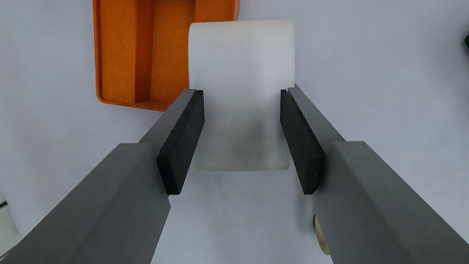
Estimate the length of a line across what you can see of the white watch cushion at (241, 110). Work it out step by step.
Physical span ≈ 6.4 cm
Edge pixels: (240, 21), (243, 171)
Span in the image = sqrt((243 - 240)^2 + (171 - 21)^2) = 150 px
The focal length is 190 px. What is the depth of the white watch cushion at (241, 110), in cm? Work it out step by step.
Distance from the camera = focal length * physical span / span in the image = 190 * 6.4 / 150 = 8.1 cm
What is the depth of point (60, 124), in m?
0.192
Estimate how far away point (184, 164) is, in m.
0.051
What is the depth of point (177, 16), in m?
0.160
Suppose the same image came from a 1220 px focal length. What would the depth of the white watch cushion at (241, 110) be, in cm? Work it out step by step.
Distance from the camera = focal length * physical span / span in the image = 1220 * 6.4 / 150 = 52.1 cm
